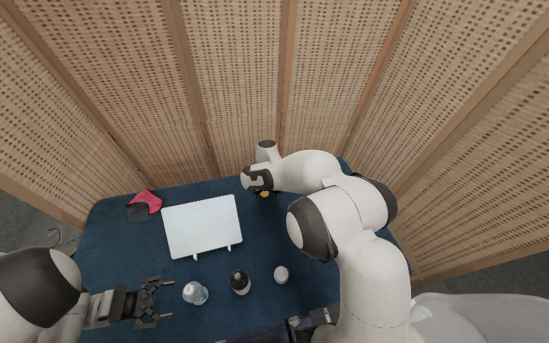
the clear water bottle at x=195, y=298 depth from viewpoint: 65.4 cm
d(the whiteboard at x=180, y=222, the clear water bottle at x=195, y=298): 29.1 cm
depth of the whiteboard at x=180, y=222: 81.4 cm
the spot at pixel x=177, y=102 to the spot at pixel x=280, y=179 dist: 89.4 cm
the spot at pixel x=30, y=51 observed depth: 74.5 cm
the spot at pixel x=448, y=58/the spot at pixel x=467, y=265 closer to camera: The spot at pixel x=448, y=58
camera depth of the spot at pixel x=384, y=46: 96.7 cm
